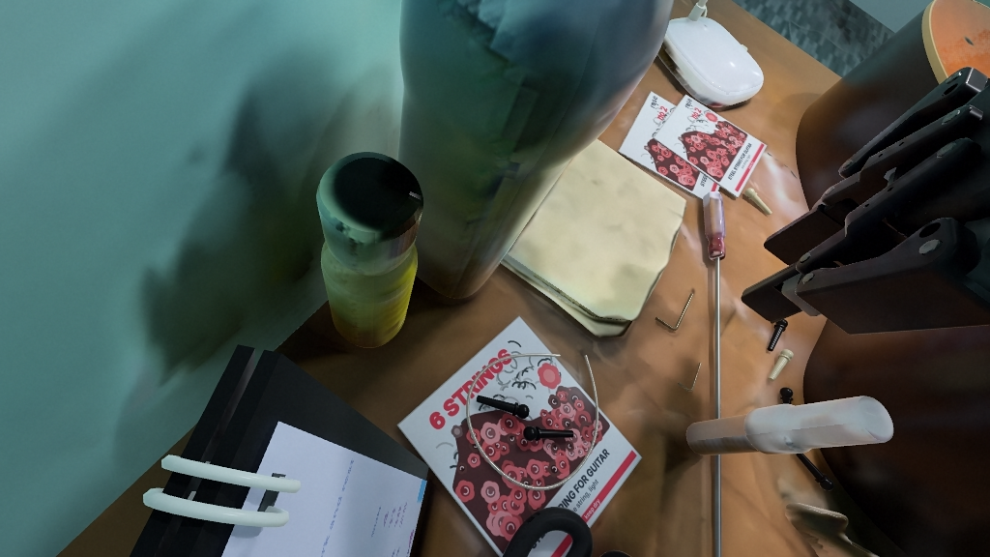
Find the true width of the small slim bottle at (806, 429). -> approx. 22 millimeters
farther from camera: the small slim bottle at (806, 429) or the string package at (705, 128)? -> the string package
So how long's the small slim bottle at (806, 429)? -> approx. 101 millimeters
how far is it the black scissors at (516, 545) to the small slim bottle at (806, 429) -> approx. 140 millimeters
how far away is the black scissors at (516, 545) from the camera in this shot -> approx. 192 millimeters
